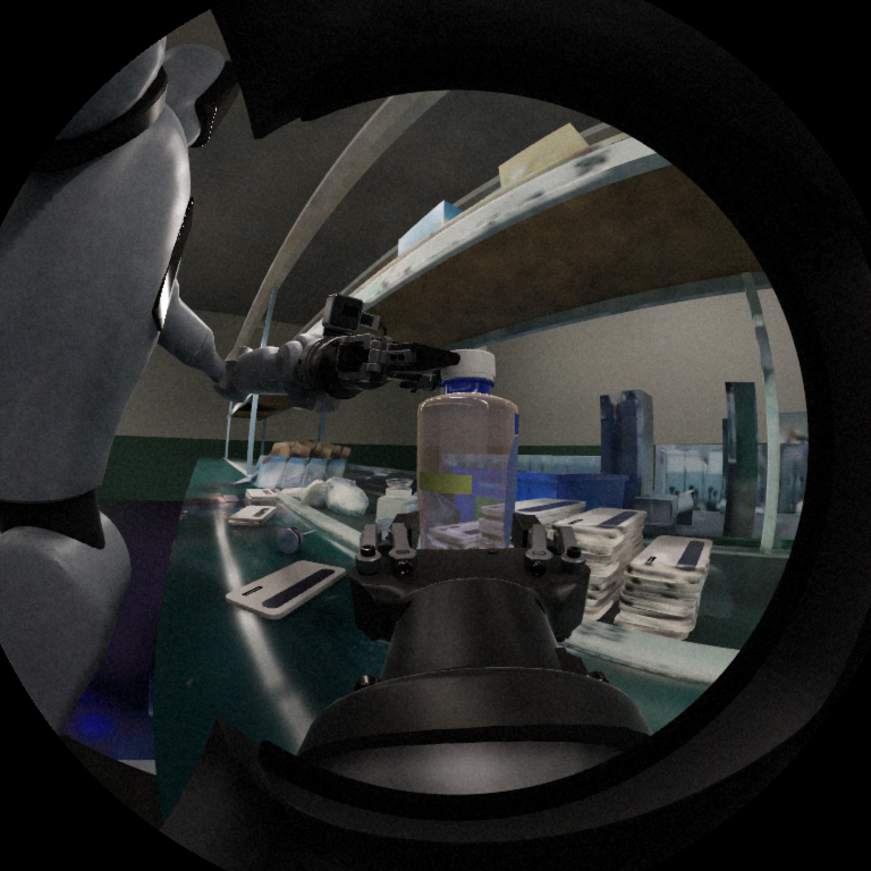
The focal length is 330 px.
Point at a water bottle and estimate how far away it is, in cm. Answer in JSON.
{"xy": [450, 424], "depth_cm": 18.9}
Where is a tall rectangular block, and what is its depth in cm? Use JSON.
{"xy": [742, 517], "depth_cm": 49.0}
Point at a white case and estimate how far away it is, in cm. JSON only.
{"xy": [612, 519], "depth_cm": 34.8}
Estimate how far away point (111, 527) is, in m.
0.235
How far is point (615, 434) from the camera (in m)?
0.905
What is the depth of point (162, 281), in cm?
21.5
